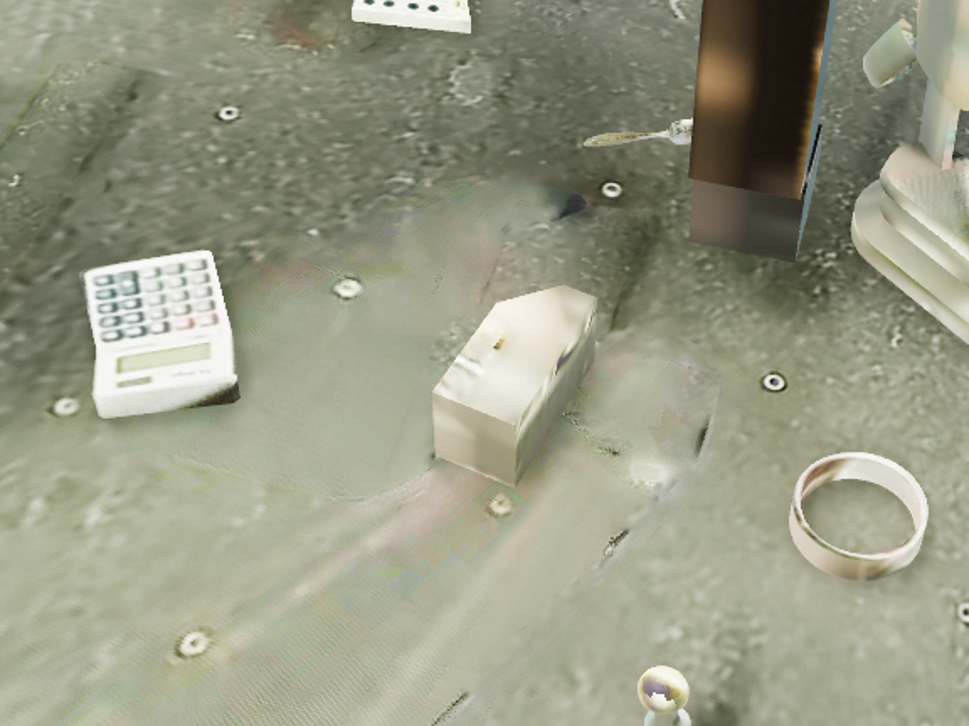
> What's the tape roll located at (900,555)'s width?
0.3 ft
> For my lab report, what is the width of the white calculator located at (177,333)?
0.3 ft
> Need to know how long the beige block located at (542,341) is before moving on.
A: 0.4 ft
B: 0.2 ft
A
> ok so the white calculator located at (177,333) and the dark brown rectangular beam located at (781,86), which one is further away from the camera in this shot
A: the white calculator
B: the dark brown rectangular beam
A
